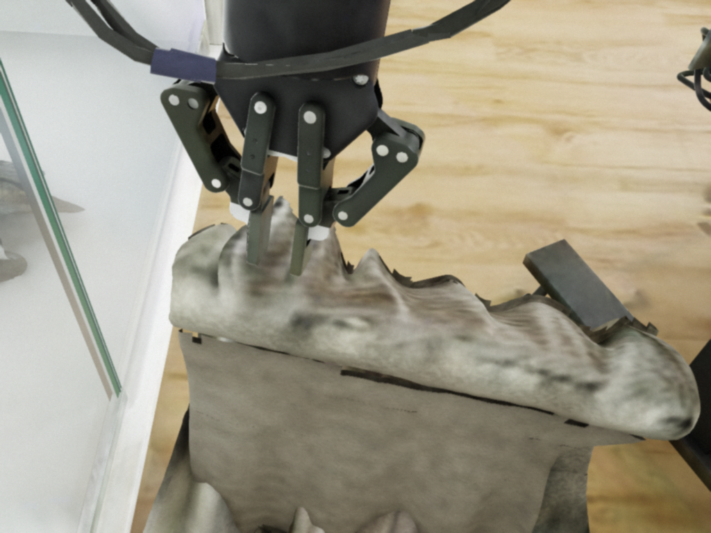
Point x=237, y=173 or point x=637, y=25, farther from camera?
point x=637, y=25
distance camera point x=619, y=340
about 453 mm
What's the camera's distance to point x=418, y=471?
about 540 mm
